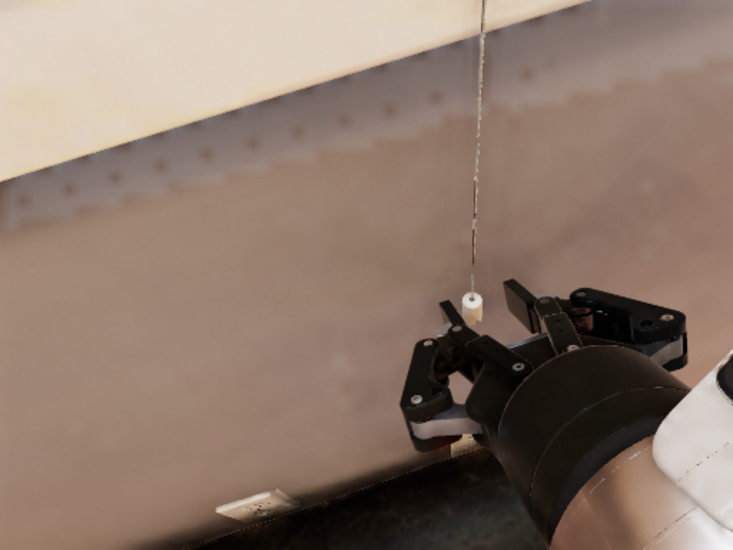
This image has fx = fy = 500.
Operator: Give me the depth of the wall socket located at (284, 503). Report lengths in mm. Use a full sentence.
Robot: The photo places the wall socket located at (284, 503) at a depth of 672 millimeters.
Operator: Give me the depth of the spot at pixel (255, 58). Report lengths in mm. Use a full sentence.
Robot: The photo places the spot at pixel (255, 58) at a depth of 157 millimeters.
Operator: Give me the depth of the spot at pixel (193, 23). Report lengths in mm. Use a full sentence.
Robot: The photo places the spot at pixel (193, 23) at a depth of 144 millimeters.
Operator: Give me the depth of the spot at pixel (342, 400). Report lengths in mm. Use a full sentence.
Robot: The photo places the spot at pixel (342, 400) at a depth of 448 millimeters.
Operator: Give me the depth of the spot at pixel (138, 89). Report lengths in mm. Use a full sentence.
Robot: The photo places the spot at pixel (138, 89) at a depth of 155 millimeters.
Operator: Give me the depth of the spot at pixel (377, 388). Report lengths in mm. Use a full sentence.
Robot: The photo places the spot at pixel (377, 388) at a depth of 448 millimeters.
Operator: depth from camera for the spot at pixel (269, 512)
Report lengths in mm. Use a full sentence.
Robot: The spot at pixel (269, 512) has a depth from the camera of 684 millimeters.
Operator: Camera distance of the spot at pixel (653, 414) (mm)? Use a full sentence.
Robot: The range from the camera to the spot at pixel (653, 414) is 150 millimeters.
